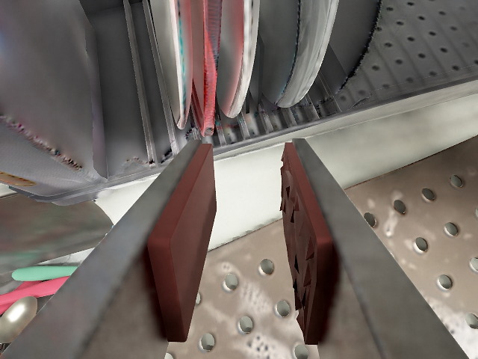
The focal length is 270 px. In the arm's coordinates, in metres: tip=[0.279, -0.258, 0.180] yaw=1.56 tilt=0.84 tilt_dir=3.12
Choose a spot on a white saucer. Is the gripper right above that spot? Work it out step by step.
White saucer: at (172, 14)
Spot straight below the gripper: (248, 247)
Offset right in the picture ≈ -0.029 m
Offset up in the picture ≈ 0.068 m
Picture right, in the arm's axes = (cos(yaw), sin(yaw)) = (cos(1.56), sin(1.56)) = (0.011, 1.000)
Picture up, in the arm's axes = (-sin(yaw), cos(yaw)) = (-1.000, 0.011)
Move = offset right × picture right + offset up × picture up = -0.029 × (0.011, 1.000) + 0.068 × (-1.000, 0.011) = (-0.068, -0.028) m
New position = tip + move = (0.279, -0.258) + (-0.068, -0.028) = (0.211, -0.286) m
Length of the move = √((-0.068)² + (-0.028)²) = 0.074 m
Lined up (within 0.02 m)? 0.074 ≥ 0.02, so no
